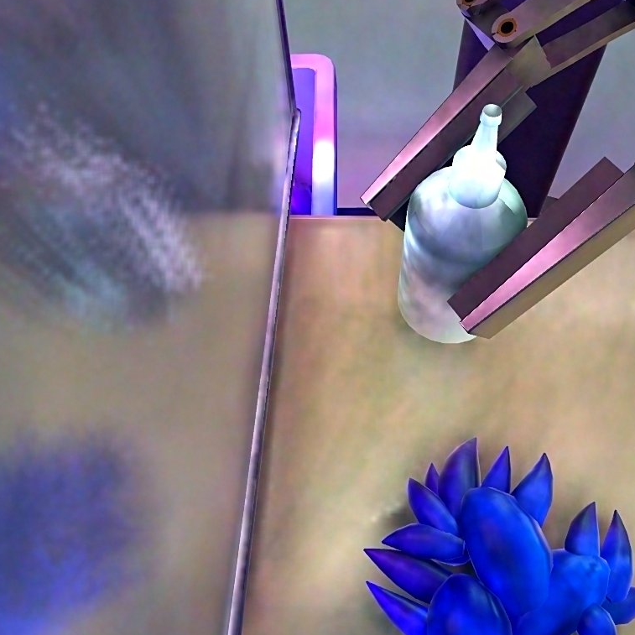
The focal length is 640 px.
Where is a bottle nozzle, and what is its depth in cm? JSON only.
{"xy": [472, 184], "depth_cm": 17.5}
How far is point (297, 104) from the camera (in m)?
0.696
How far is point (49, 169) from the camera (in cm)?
7.7
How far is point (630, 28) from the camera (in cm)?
20.5
